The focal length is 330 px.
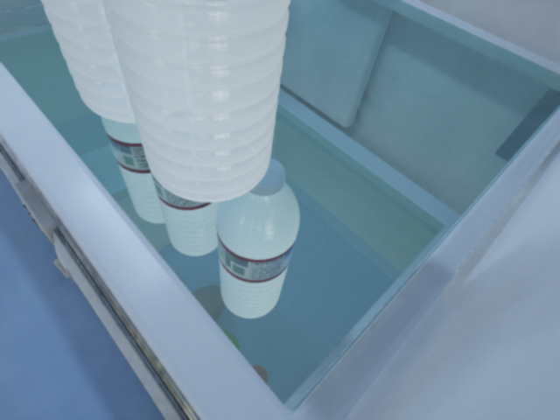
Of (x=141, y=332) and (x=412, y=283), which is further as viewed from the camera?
(x=412, y=283)

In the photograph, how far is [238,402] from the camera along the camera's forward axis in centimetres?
11.7

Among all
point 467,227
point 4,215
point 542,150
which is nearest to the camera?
point 467,227

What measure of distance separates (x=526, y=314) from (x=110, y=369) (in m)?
0.560

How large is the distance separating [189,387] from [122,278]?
0.052 meters

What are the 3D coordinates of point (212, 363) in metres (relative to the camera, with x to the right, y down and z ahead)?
(-0.025, 0.057, 0.124)

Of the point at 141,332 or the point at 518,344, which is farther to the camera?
the point at 141,332

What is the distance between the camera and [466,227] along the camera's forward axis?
0.586 feet

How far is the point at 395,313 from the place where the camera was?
0.472 feet

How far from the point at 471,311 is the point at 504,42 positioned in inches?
13.29

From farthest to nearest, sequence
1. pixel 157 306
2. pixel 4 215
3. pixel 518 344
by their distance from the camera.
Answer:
pixel 4 215 → pixel 157 306 → pixel 518 344

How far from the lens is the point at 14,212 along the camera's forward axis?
631 millimetres

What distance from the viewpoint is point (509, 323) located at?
76 millimetres

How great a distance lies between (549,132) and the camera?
0.243 m

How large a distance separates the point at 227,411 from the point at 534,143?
0.842 ft

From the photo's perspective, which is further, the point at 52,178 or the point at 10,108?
the point at 10,108

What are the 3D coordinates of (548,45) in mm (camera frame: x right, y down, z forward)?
(270, -166, 335)

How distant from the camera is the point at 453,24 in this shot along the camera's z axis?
0.345 meters

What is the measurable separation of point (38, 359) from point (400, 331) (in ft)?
1.841

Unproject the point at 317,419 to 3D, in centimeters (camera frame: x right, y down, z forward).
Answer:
(1.3, 7.4, 11.7)

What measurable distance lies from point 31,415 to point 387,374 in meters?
0.525

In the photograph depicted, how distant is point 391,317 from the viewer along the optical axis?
14.3 cm

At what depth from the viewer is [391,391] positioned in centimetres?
12.1
